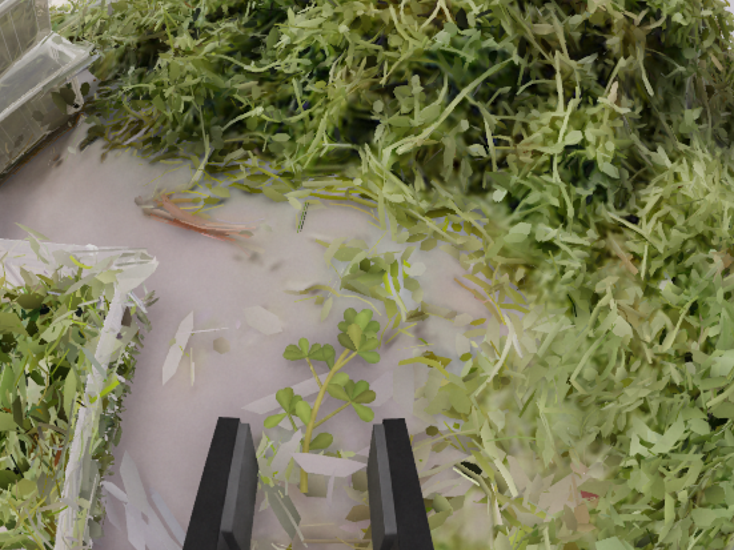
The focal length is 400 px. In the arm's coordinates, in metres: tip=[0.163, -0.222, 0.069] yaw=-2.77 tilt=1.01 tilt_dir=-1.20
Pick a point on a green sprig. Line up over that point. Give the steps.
Green sprig: pixel (361, 330)
Spot straight below the gripper: (313, 451)
Offset right in the picture: about 0.017 m
Offset up in the picture: about 0.044 m
Picture right, in the arm's axes = (cos(yaw), sin(yaw)) = (cos(-2.77), sin(-2.77)) = (-0.932, -0.363)
Picture up, in the arm's axes = (-sin(yaw), cos(yaw)) = (0.363, -0.932)
Move = offset right * picture right + offset up * picture up = 0.017 * (-0.932, -0.363) + 0.044 * (0.363, -0.932) = (0.000, -0.047) m
New position = tip + move = (0.163, -0.222) + (0.000, -0.047) = (0.163, -0.269) m
Length of the move = sqrt(0.000^2 + (-0.047)^2) = 0.047 m
Lined up already (within 0.02 m)? 0.047 >= 0.02, so no
